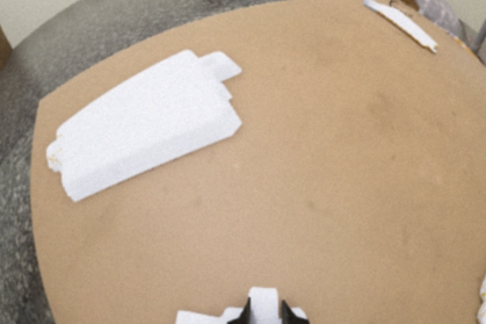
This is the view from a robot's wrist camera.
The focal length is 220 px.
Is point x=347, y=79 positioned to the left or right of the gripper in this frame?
right
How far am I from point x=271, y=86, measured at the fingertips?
21.4 centimetres
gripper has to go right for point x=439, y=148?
yes
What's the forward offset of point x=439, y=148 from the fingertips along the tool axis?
7.0 centimetres
